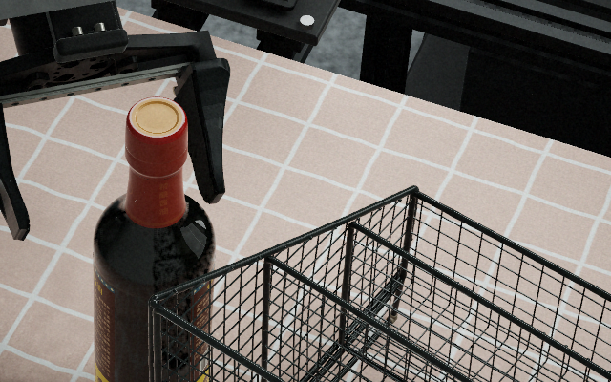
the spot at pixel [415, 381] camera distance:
1.33 meters.
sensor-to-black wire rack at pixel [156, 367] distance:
1.09 meters.
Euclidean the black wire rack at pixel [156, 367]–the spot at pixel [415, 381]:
0.27 meters.
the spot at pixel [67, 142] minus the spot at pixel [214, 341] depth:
0.39 meters.
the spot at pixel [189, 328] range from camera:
1.06 meters.
